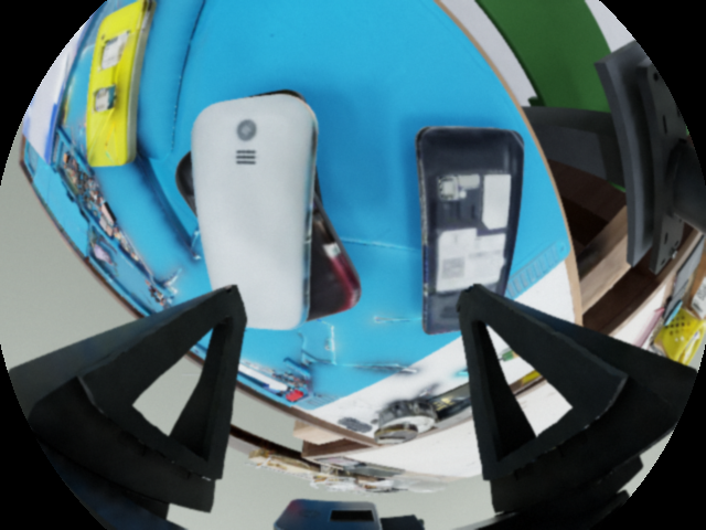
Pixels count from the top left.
How far forward until the jaws are level with the point at <162, 145>? Roughly is fine. Answer: about 7 centimetres
Teleop here — fingers closer to the white phone at <241, 209> or the small round tin at <409, 430>? Answer: the white phone
What direction, left or right, puts the gripper in line with the opened black phone at <457, 188>? Answer: right
The gripper needs to line up with the yellow phone at <108, 125>; what side-to-side move does that take? Roughly is fine. Answer: left by 16 centimetres
Give me the range from the camera to the opened black phone at <457, 188>. Roughly is fine. Answer: about 11 centimetres
